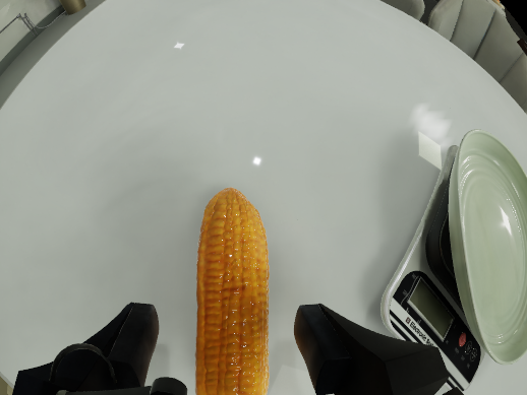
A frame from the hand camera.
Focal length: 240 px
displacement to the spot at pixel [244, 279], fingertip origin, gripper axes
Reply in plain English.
The move is 9 mm to the right, 20 mm up and 8 mm forward.
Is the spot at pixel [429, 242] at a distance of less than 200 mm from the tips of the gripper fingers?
Yes
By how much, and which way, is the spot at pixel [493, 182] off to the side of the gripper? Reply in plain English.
About 249 mm to the right, I think.
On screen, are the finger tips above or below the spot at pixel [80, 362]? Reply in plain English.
In the picture, the finger tips are above the spot at pixel [80, 362].
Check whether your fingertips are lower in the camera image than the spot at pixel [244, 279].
Yes.
